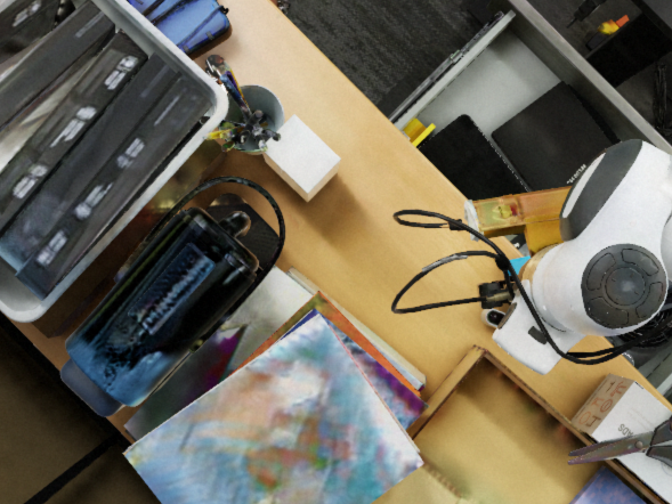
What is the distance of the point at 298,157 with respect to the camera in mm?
1007

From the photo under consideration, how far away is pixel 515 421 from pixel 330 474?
0.332 meters

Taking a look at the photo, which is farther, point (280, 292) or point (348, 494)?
point (280, 292)

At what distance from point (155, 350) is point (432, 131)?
1.864ft

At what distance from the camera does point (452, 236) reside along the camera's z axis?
1135mm

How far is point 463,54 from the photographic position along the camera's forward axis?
1261 millimetres

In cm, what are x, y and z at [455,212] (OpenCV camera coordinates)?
(15.0, -4.9, 113.6)

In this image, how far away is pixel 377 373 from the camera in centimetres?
95.1

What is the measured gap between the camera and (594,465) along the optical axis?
1127 millimetres

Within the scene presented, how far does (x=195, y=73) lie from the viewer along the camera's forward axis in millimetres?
981

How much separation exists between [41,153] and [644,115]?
5.171ft

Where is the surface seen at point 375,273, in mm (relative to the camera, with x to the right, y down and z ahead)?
(50, 26, 1130)

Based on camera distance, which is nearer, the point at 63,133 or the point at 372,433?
the point at 372,433

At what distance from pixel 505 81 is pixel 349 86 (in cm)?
27.9

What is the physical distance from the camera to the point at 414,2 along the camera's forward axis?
2.116m

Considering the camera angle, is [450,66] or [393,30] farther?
[393,30]

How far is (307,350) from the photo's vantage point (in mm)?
885
